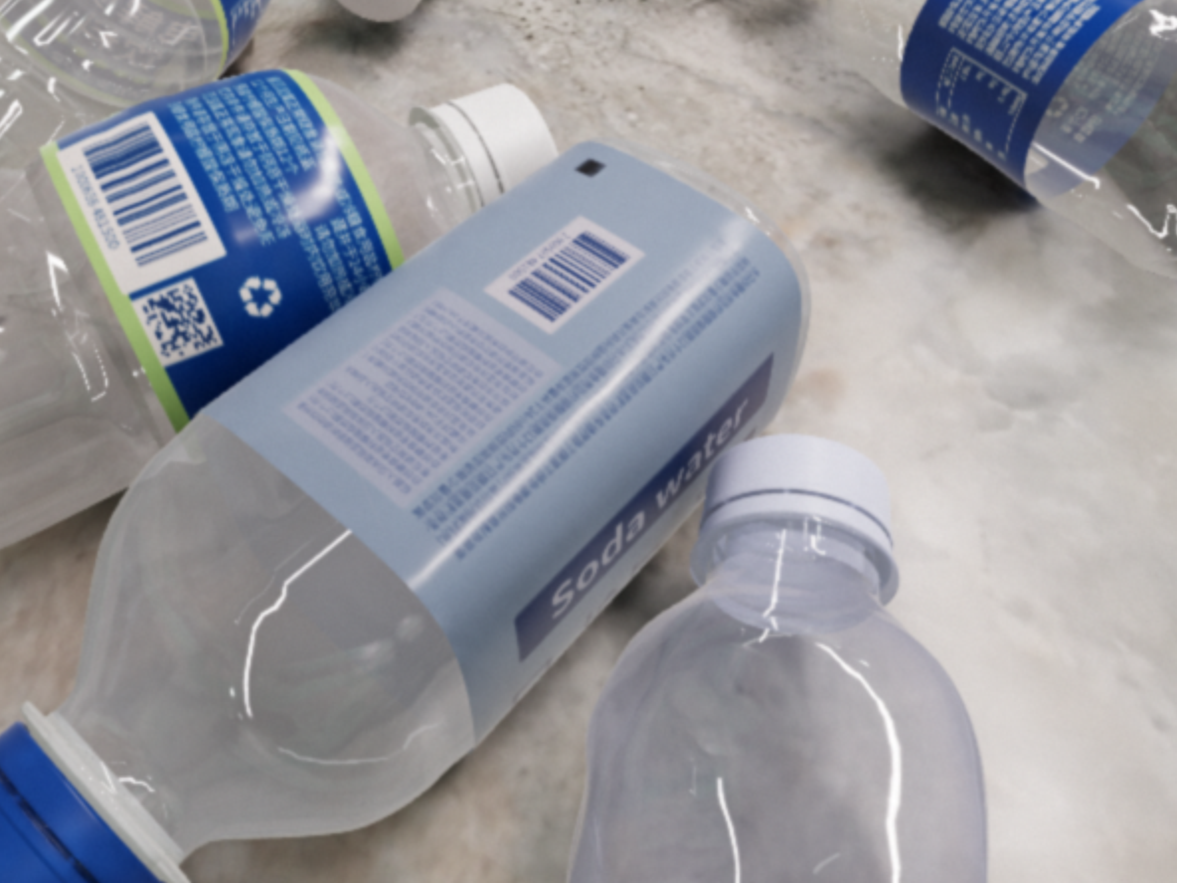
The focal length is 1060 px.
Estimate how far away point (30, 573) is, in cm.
19.3
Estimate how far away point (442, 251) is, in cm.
17.2
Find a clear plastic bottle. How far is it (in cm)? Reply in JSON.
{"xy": [647, 289], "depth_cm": 16.7}
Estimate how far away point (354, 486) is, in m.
0.140
